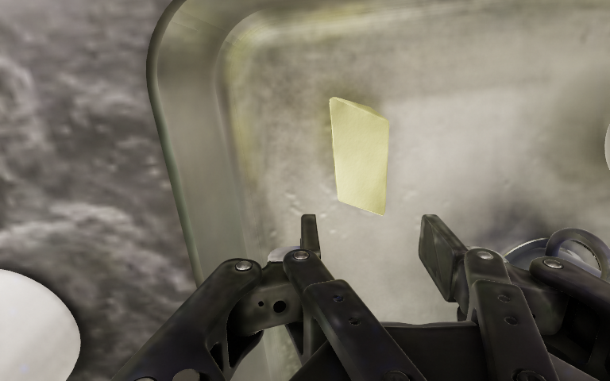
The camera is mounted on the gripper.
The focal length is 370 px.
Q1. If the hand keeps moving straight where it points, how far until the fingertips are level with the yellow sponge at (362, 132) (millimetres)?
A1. 100 millimetres in the pointing direction.

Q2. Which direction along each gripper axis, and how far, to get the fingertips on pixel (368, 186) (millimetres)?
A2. The gripper should go 17 millimetres right, 11 millimetres down and 96 millimetres forward.

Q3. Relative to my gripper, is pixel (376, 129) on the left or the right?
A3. Hmm, right.

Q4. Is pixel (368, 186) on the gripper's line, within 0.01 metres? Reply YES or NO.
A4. NO.

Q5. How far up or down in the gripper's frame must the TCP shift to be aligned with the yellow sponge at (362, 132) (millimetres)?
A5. It's 27 millimetres up.

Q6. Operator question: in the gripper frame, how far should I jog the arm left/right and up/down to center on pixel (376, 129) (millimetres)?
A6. The in-plane displacement from the gripper axis to pixel (376, 129) amounts to 23 millimetres right and 28 millimetres up.

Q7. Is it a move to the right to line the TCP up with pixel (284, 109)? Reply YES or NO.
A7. NO.

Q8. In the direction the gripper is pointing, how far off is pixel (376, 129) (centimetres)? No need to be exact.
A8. 10 centimetres or so.

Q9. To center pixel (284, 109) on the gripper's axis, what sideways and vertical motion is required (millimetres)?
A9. The in-plane displacement from the gripper axis to pixel (284, 109) amounts to 43 millimetres left and 37 millimetres up.

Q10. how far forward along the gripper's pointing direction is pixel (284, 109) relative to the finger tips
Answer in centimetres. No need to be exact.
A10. Approximately 14 centimetres.

